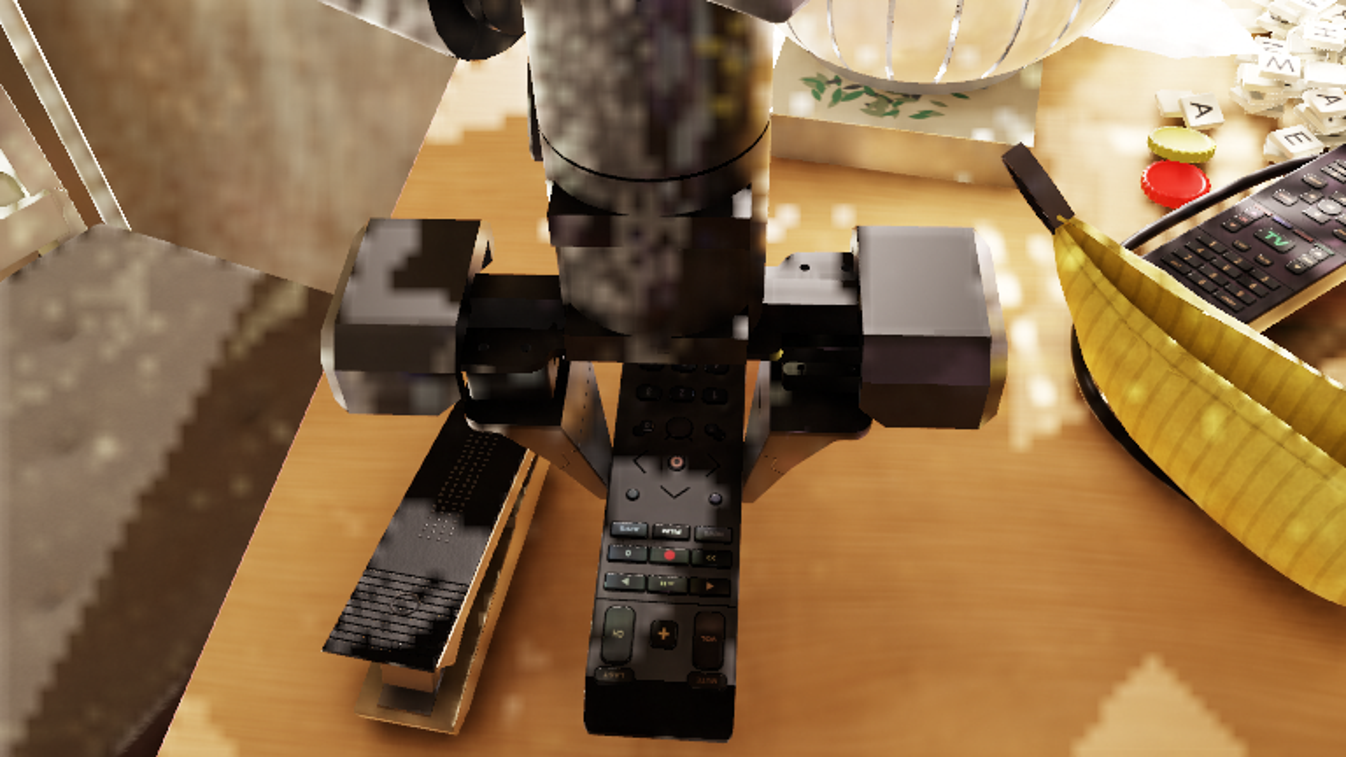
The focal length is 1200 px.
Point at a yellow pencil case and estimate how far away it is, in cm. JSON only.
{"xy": [1189, 412], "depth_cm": 42.9}
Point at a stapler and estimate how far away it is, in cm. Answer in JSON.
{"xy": [465, 535], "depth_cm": 40.2}
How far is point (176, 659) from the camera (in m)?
0.702
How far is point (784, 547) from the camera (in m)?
0.450
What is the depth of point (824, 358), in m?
0.341
